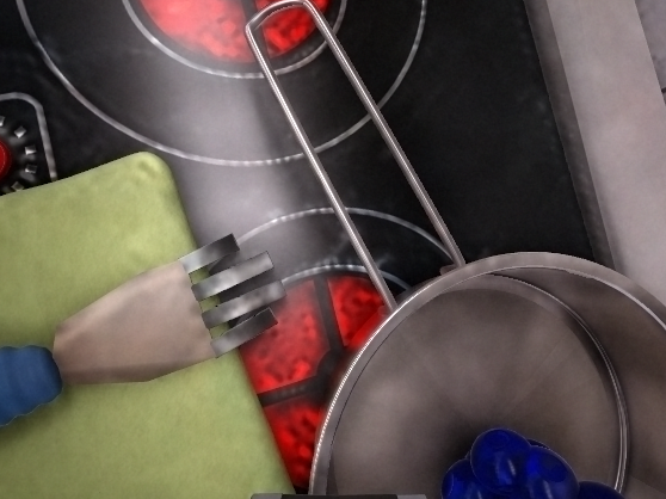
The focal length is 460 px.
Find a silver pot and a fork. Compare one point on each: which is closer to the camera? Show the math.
Silver pot: pixel (543, 365), depth ≈ 13.0 cm
Fork: pixel (111, 338), depth ≈ 10.4 cm
Depths: 10.4 < 13.0
Answer: fork
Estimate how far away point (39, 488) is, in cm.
10.1
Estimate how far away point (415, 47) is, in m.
0.134
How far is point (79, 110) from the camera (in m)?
0.116
